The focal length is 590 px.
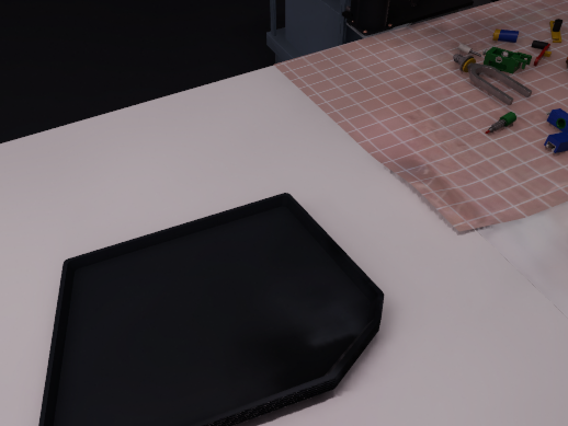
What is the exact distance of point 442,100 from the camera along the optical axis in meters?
1.302

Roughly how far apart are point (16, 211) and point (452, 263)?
776 millimetres

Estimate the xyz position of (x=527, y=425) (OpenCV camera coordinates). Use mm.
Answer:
(293, 262, 773)

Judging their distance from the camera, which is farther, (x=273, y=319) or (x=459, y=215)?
(x=459, y=215)

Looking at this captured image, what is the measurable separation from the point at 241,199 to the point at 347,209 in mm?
187

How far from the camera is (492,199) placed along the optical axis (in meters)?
1.075

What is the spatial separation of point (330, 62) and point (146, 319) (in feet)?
2.727

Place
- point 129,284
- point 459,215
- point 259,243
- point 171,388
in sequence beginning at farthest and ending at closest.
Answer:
1. point 459,215
2. point 259,243
3. point 129,284
4. point 171,388

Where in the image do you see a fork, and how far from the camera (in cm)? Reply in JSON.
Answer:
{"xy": [463, 61], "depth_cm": 135.6}

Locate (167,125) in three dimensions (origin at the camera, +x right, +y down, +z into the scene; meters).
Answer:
(-0.255, -0.191, 1.266)

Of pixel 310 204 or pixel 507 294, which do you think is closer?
pixel 507 294

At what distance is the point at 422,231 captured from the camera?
1.021m

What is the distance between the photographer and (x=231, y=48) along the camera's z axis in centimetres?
307.0

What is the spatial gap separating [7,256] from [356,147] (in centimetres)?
69.0

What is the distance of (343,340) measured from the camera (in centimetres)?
82.7

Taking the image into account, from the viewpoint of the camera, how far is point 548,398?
0.801 meters

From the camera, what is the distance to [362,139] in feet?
3.967

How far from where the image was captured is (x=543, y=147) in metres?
1.179
